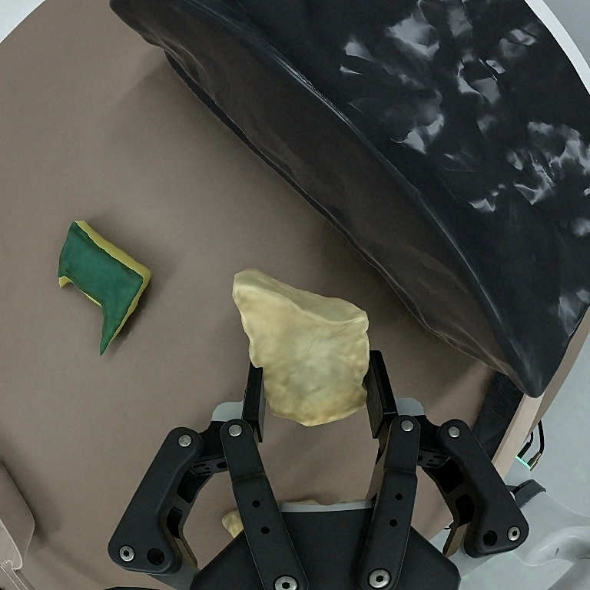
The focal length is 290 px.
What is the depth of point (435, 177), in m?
0.161
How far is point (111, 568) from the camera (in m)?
0.193
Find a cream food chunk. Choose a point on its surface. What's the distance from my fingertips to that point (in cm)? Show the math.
Where the fingertips would meet: pixel (315, 360), depth ~ 14.2 cm
Cream food chunk: pixel (310, 387), depth ~ 13.1 cm
Forward = object depth - fingertip depth = 13.1 - 14.2 = -1.1 cm
Right of the fingertips ~ -0.3 cm
Down from the fingertips ~ 1.0 cm
Distance = sqrt(forward**2 + right**2 + down**2) = sqrt((-1.1)**2 + (-0.3)**2 + 1.0**2) = 1.5 cm
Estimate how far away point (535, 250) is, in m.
0.151
